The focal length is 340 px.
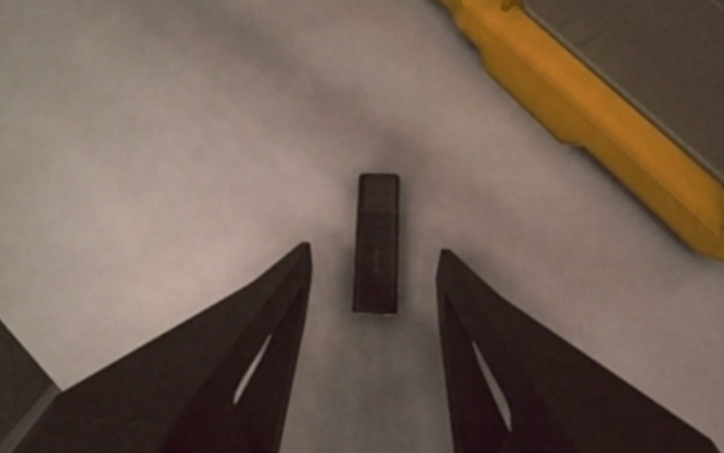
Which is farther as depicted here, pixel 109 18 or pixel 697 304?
pixel 109 18

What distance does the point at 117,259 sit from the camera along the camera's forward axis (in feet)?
0.487

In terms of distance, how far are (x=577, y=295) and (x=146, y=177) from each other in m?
0.194

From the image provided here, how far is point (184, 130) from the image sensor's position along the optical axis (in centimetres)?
16.4

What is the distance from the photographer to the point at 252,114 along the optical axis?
165 mm

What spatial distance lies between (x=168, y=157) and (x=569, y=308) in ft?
0.613

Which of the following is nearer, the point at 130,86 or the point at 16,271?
the point at 16,271

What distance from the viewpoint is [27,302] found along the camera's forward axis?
145 millimetres

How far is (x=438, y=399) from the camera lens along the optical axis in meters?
0.130

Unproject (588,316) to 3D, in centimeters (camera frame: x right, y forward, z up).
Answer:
(9.0, 13.6, -3.5)

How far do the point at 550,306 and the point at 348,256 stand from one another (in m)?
0.084

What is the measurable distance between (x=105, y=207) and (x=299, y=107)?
9.9 centimetres

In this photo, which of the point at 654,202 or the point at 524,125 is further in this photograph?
the point at 524,125

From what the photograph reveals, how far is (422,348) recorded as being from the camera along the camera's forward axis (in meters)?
0.135

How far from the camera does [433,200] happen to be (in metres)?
0.151

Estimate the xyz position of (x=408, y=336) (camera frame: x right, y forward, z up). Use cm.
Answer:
(1.9, 13.7, -4.3)

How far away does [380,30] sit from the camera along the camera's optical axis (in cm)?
17.6
